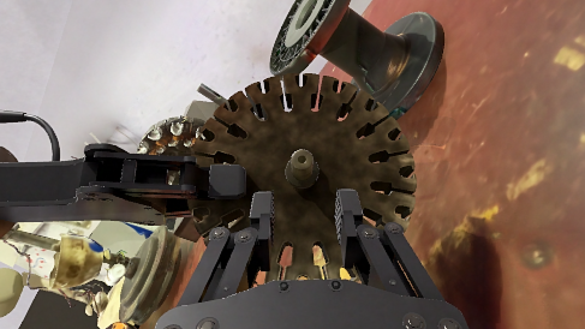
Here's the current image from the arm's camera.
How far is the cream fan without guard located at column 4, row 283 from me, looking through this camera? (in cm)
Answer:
95.9
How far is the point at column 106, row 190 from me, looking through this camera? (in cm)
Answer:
18.7
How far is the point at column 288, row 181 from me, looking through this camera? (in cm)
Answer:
21.8
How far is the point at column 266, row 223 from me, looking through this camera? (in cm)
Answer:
15.3
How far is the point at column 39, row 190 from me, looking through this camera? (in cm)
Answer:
21.0
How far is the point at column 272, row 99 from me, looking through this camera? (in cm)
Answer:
23.5
